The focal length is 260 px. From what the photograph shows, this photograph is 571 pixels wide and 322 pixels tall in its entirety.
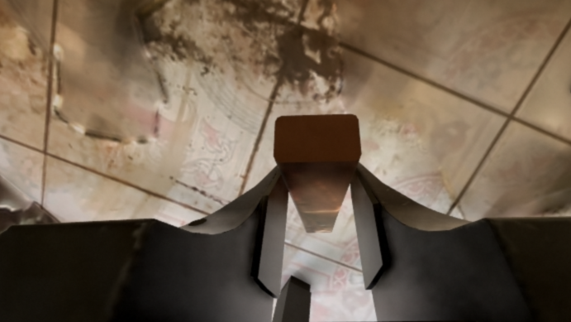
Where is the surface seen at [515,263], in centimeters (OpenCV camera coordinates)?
(2.6, 1.2, 2.6)

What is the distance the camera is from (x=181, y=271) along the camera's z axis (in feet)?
0.14

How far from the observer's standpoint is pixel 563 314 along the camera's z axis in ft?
0.07

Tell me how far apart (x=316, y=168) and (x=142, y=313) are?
8.4 cm

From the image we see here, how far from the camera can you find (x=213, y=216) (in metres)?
0.08

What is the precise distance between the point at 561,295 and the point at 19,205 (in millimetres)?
612

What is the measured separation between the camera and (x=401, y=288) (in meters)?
0.07

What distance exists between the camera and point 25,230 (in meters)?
0.04

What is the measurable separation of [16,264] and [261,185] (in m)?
0.08

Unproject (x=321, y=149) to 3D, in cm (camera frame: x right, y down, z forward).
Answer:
(1.6, -0.5, 10.4)

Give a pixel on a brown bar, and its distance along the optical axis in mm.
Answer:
[307,163], 104 mm

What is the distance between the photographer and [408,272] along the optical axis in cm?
6.0

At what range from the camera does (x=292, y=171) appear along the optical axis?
114 mm

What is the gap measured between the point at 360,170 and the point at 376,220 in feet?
0.14

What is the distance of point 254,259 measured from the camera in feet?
0.27
